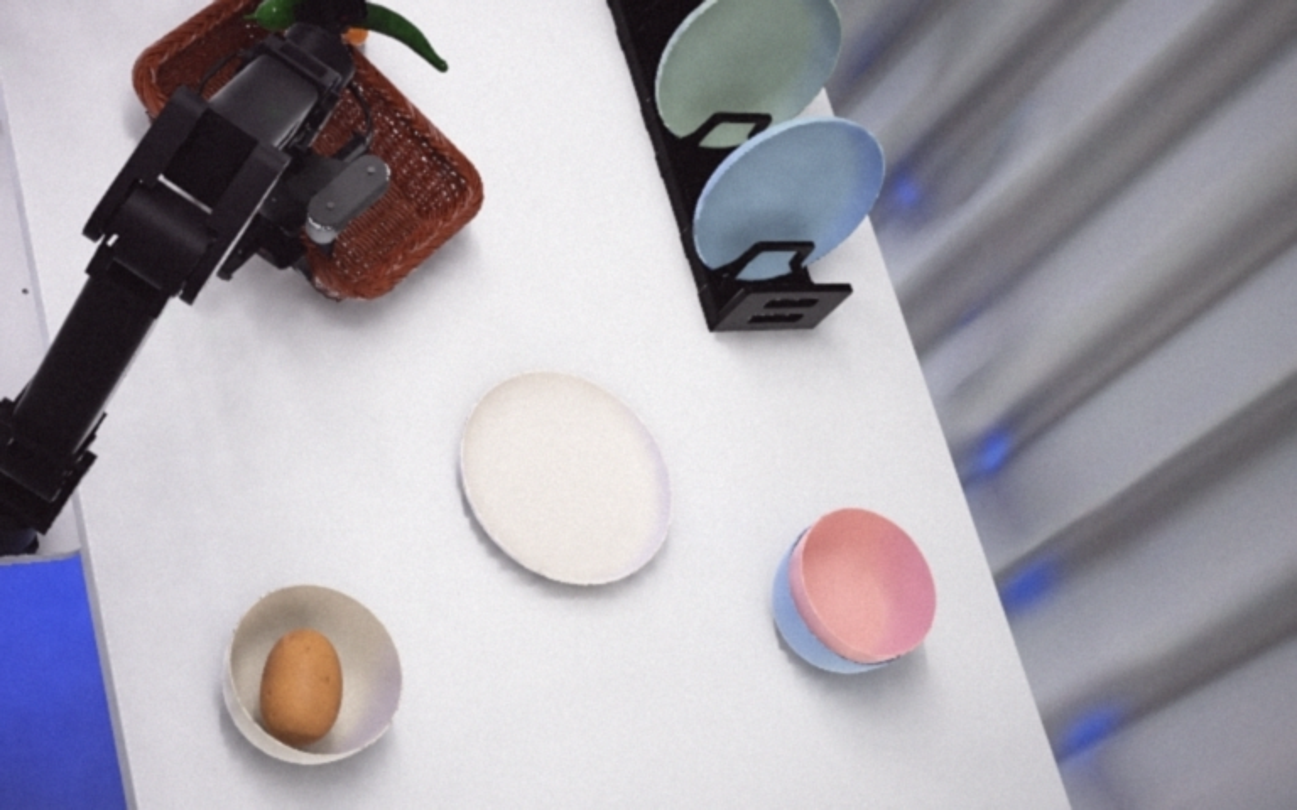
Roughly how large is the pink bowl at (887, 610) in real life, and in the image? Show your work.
Real span ~ 14.1 cm
Edge pixels: (807, 531), (920, 644)
Span in pixels = sqrt((920 - 807)**2 + (644 - 531)**2) = 160 px
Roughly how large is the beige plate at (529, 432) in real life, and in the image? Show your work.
Real span ~ 20.4 cm
Edge pixels: (482, 394), (648, 560)
Span in pixels = sqrt((648 - 482)**2 + (560 - 394)**2) = 235 px
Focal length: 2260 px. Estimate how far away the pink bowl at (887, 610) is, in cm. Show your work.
Distance from the camera = focal length * real span / span in pixels = 2260 * 14.1 / 160 = 199.2 cm
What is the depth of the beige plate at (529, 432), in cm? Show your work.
Distance from the camera = focal length * real span / span in pixels = 2260 * 20.4 / 235 = 196.2 cm
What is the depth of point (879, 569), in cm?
206.0
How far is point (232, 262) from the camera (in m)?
1.808
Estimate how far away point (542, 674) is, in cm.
189.3
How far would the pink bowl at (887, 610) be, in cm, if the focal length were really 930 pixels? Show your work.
Distance from the camera = focal length * real span / span in pixels = 930 * 14.1 / 160 = 82.0 cm
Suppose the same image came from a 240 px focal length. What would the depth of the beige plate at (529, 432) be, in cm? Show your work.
Distance from the camera = focal length * real span / span in pixels = 240 * 20.4 / 235 = 20.8 cm
